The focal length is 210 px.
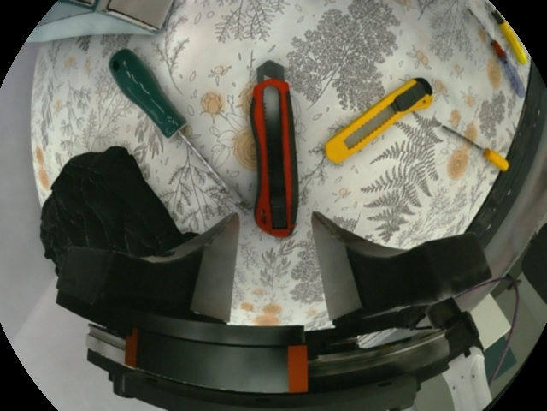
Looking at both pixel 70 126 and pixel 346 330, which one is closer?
pixel 346 330

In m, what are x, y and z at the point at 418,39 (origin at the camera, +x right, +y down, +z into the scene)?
(0.138, -0.158, 0.114)

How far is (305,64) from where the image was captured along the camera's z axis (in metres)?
0.138

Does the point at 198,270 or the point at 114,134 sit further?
the point at 114,134

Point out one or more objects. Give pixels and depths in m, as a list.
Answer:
- yellow-orange screwdriver (491, 155): 0.148 m
- red utility knife (284, 197): 0.184 m
- long green screwdriver (144, 93): 0.123 m
- yellow utility knife (397, 104): 0.139 m

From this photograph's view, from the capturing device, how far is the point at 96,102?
0.463 ft

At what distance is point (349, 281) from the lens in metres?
0.074

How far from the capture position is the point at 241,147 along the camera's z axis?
174 mm

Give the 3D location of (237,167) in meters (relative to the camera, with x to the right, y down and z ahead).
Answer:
(-0.033, -0.035, 0.182)

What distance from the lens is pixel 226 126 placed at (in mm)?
164

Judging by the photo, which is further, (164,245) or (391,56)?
(164,245)

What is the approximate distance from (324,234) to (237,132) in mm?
113

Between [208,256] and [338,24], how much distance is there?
19.4 centimetres

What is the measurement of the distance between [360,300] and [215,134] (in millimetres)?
163

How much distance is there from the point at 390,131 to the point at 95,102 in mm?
305

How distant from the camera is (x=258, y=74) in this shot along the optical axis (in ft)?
0.439

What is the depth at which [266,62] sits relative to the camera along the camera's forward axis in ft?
0.431

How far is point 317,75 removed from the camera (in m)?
0.143
